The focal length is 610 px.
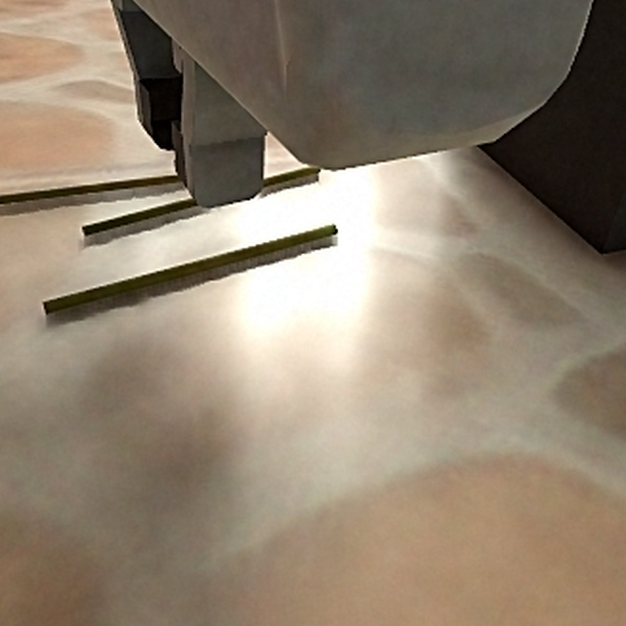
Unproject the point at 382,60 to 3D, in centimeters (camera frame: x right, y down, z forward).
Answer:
(0.7, -2.7, 5.6)

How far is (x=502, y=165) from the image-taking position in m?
0.246

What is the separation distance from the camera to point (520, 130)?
0.229 meters

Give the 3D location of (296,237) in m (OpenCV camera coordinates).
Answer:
(-0.004, -0.032, 0.200)

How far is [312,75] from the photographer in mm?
56

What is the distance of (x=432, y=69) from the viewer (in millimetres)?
59

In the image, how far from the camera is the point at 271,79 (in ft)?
0.212

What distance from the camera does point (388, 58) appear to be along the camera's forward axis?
0.056m

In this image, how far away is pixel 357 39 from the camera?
5.3 cm

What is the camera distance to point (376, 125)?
60mm

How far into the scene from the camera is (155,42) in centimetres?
16.1
